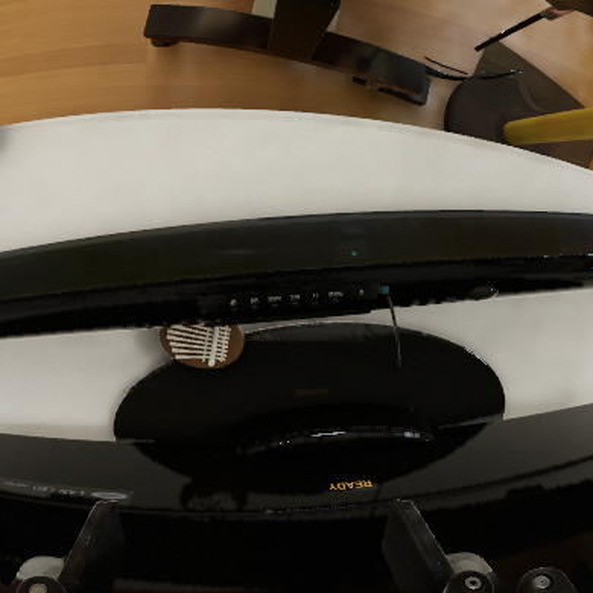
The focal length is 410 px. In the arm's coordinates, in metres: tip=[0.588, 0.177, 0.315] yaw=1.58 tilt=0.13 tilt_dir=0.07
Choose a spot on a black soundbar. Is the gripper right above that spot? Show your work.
Black soundbar: at (143, 286)
Going straight down, the gripper lands at: (245, 314)
Gap right in the image ~ -0.067 m
Gap up in the image ~ 0.044 m
Image right, in the arm's axes = (cos(yaw), sin(yaw)) = (cos(1.58), sin(1.58)) = (-0.009, 1.000)
Image up, in the arm's axes = (-sin(yaw), cos(yaw)) = (-1.000, -0.009)
Move = gap right * image right + gap up * image up = -0.067 * (-0.009, 1.000) + 0.044 * (-1.000, -0.009) = (-0.043, -0.067) m
Goal = tip + move = (0.588, 0.177) + (-0.043, -0.067) = (0.545, 0.110) m
Distance to move = sqrt((-0.043)**2 + (-0.067)**2) = 0.080 m
Lined up (within 0.02 m)? 0.080 >= 0.02, so no
